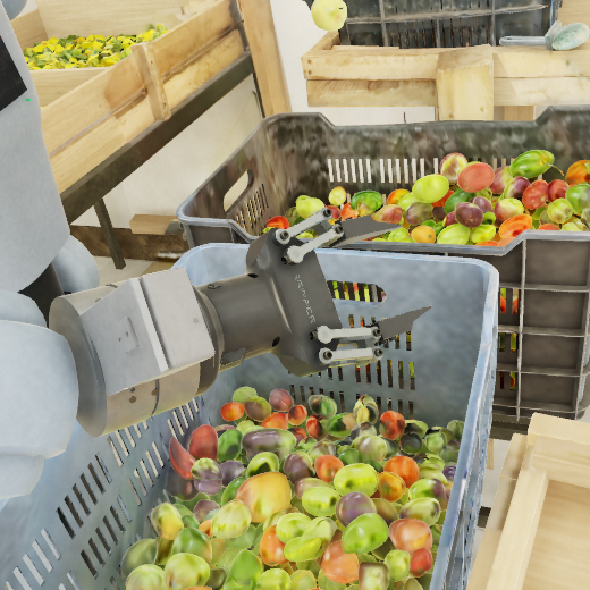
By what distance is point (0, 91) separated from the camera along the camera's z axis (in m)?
0.696

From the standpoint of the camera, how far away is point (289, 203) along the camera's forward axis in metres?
1.355

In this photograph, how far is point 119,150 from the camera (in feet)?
4.919

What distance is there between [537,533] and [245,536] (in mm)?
394

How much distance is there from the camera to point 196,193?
104.7 centimetres

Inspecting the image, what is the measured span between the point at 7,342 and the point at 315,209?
958 mm

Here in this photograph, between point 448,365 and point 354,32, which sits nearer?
point 448,365

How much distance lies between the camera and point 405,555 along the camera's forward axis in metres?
0.699

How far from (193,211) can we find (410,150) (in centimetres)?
40.6

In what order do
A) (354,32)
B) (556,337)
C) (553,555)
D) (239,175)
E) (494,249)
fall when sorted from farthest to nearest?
1. (354,32)
2. (239,175)
3. (556,337)
4. (494,249)
5. (553,555)

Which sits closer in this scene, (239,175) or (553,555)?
(553,555)

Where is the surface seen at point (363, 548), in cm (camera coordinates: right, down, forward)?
(6.9, 25.6, 70.7)

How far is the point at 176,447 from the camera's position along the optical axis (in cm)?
87.2

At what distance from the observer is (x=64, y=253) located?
3.043 ft

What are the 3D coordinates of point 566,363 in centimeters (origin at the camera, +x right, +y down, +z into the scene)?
(35.6, 9.0, 92.4)

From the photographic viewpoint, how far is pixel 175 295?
30.4cm

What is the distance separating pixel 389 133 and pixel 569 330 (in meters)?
0.492
